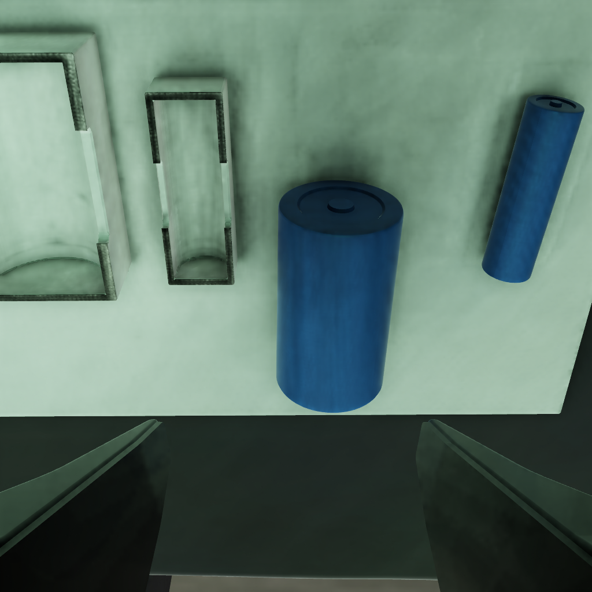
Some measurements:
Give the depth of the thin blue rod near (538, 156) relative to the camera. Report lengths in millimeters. 172 millimetres
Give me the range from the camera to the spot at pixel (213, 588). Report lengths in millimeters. 1546 millimetres
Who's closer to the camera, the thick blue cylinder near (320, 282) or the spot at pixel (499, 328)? the thick blue cylinder near (320, 282)
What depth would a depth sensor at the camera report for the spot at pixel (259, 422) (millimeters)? 249 millimetres
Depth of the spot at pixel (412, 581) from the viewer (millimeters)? 1534 millimetres
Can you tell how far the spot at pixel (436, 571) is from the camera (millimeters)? 114 millimetres
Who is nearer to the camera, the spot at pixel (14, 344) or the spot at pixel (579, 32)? the spot at pixel (579, 32)
